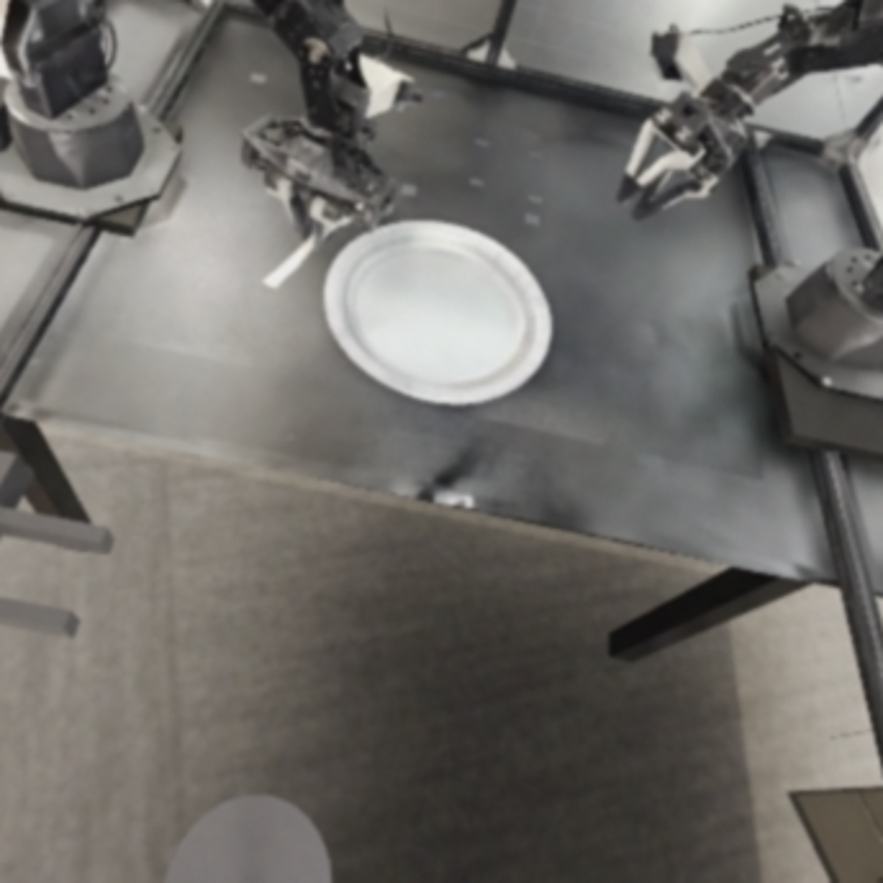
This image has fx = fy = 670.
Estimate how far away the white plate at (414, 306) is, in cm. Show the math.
Real size: about 26.0 cm
Edges: (328, 275), (546, 348)
Apparent size = sqrt((546 - 328)^2 + (348 - 275)^2) = 230 px
Distance from the camera = focal length * real size / apparent size = 670 * 26.0 / 230 = 75.7 cm
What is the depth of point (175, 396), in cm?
67.0
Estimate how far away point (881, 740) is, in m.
0.594
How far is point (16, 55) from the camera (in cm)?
63.0
